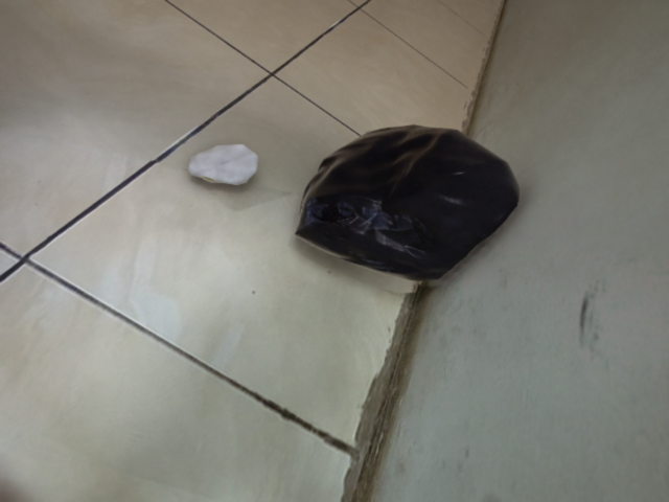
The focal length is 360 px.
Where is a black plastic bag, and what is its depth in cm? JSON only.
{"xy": [392, 204], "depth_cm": 35.2}
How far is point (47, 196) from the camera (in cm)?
31.9
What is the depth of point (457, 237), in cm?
35.0
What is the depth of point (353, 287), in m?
0.41
